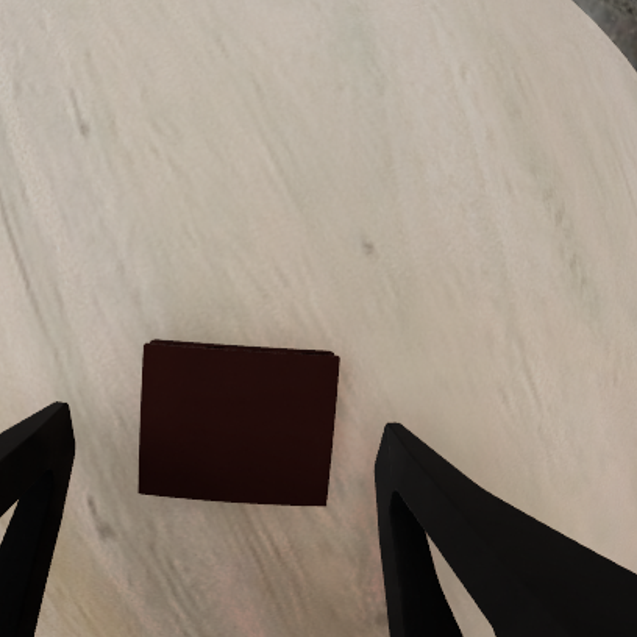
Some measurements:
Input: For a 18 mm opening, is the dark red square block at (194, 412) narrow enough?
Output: No
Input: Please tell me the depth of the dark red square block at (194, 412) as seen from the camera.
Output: 0.119 m
